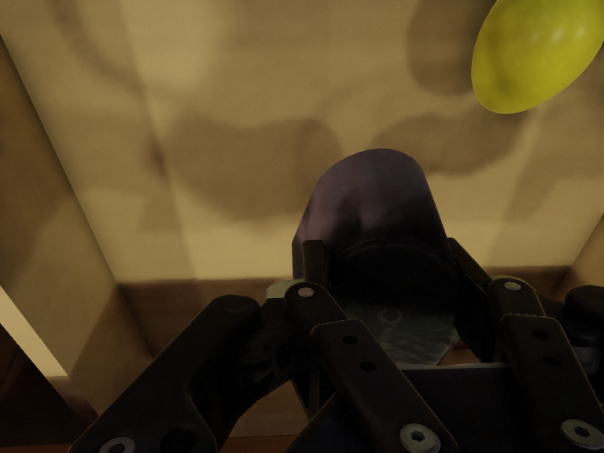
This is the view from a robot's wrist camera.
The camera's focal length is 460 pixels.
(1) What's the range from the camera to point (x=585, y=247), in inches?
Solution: 11 in.
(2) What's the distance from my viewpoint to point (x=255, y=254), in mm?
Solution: Approximately 266 mm.
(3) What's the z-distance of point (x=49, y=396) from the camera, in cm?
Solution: That's 24 cm.
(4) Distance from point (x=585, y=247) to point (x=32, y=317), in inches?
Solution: Approximately 11 in.
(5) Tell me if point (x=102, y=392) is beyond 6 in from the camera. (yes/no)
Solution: Yes
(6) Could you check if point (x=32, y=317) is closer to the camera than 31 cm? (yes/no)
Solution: Yes
